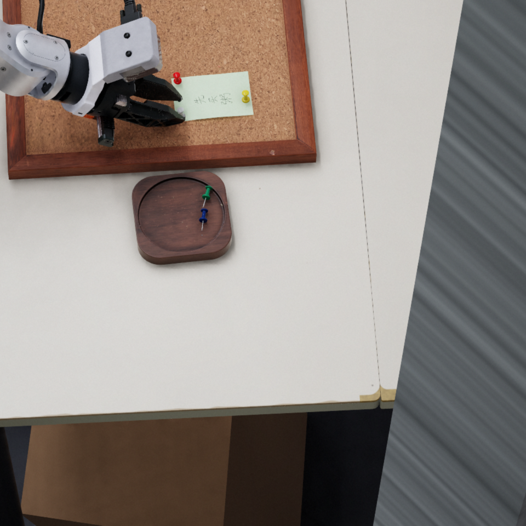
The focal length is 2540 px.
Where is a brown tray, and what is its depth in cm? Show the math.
Pixel: (158, 221)
Opposite edges: (134, 222), (229, 212)
Span in the image = √((229 − 134)² + (222 − 212)²) = 96 px
Physical span ≈ 9.1 cm
Depth = focal length × physical span ÷ span in the image = 2540 × 9.1 ÷ 96 = 240.8 cm
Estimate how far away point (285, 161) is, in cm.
246.6
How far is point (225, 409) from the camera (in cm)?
234.6
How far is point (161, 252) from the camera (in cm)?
240.7
